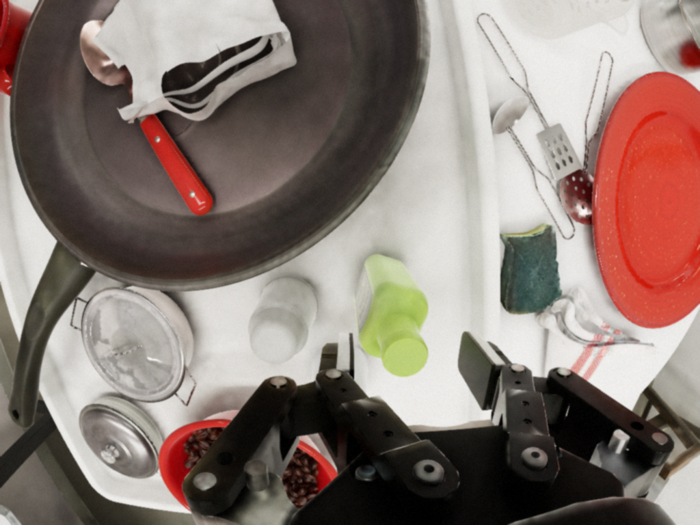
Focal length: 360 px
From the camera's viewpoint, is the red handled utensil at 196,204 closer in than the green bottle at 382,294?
no
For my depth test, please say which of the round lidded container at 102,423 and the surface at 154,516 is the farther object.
the surface at 154,516
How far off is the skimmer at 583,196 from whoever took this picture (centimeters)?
25.3 cm
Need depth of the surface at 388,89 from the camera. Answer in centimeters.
21.1 cm
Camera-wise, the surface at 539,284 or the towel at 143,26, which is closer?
the towel at 143,26
